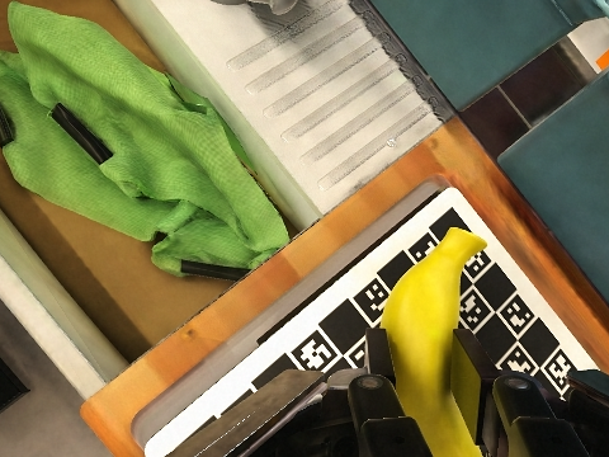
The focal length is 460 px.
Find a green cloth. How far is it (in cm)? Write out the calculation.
Location: (164, 169)
Opposite edges: (91, 219), (174, 79)
Apparent size = √((174 − 91)² + (219 − 79)²) = 163 px
Physical size ≈ 12.6 cm
Depth = focal length × physical size / apparent size = 460 × 12.6 / 163 = 35.6 cm
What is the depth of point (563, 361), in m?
0.26
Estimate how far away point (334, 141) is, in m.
0.29
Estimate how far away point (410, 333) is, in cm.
16.0
